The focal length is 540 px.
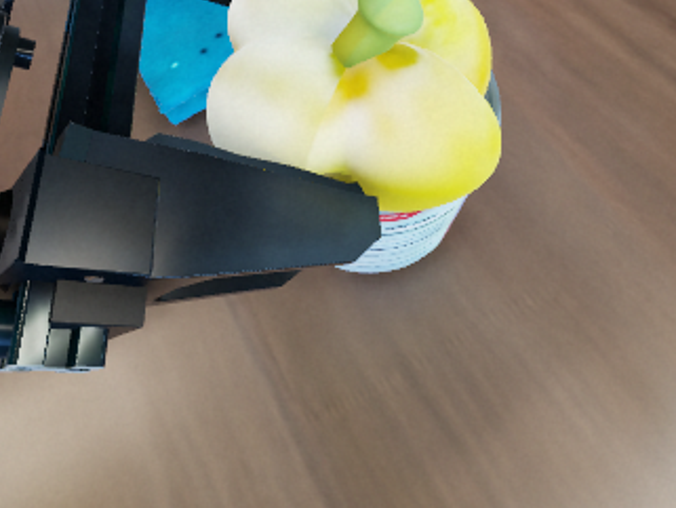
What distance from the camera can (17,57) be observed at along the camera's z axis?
58mm

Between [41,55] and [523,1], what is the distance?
21.0 cm

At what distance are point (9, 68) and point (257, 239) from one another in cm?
3.5

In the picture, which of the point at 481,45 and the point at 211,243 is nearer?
the point at 211,243

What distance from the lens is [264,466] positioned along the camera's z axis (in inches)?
6.60

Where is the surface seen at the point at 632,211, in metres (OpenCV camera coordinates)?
(0.093, -0.017, 0.191)

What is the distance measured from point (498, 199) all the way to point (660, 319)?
5.4cm

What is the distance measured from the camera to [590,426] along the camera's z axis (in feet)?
0.565

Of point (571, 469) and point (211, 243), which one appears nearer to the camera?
point (211, 243)

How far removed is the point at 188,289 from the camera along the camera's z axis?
0.280 ft

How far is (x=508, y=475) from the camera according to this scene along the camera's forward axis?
168mm

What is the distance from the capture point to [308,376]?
0.175m

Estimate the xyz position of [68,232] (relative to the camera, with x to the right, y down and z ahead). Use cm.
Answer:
(-2.8, -0.2, 5.4)

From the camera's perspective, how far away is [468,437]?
0.171 m

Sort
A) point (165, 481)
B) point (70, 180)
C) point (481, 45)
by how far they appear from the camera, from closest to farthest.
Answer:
1. point (70, 180)
2. point (481, 45)
3. point (165, 481)

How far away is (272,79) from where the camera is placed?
73mm

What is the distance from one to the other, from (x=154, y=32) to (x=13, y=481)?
161 mm
